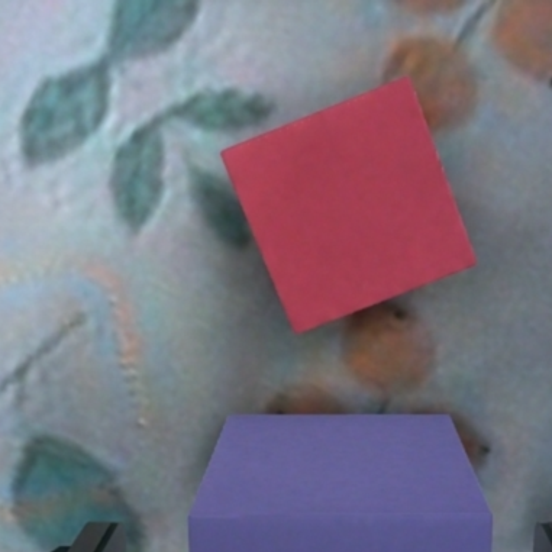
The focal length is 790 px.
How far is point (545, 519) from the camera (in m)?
0.18
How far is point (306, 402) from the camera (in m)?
0.18
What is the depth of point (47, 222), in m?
0.17
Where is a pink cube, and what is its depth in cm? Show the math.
Pixel: (329, 249)
Edge pixels: (313, 113), (388, 299)
Size in pixels = sqrt((388 - 313)^2 + (299 - 113)^2) = 201 px
Real size: about 3.4 cm
Depth = focal length * real size / size in pixels = 790 * 3.4 / 201 = 13.4 cm
